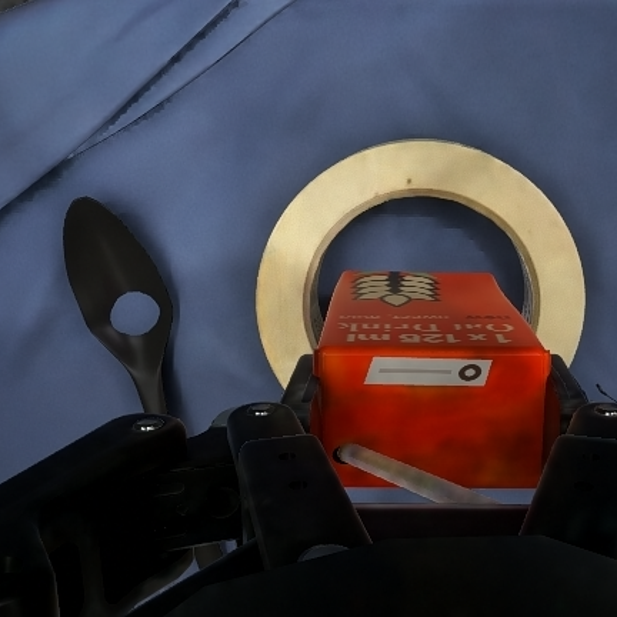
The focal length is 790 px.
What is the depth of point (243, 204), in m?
0.285
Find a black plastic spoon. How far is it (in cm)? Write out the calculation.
Pixel: (96, 269)
Endpoints: (85, 321), (167, 289)
Size in pixels = sqrt((167 - 85)**2 + (321 - 289)**2) = 88 px
Actual size ~ 3.3 cm
Depth = focal length * actual size / size in pixels = 790 * 3.3 / 88 = 29.6 cm
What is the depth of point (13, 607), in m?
0.087
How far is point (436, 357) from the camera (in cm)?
16.3
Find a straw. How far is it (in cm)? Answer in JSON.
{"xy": [409, 474], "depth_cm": 15.1}
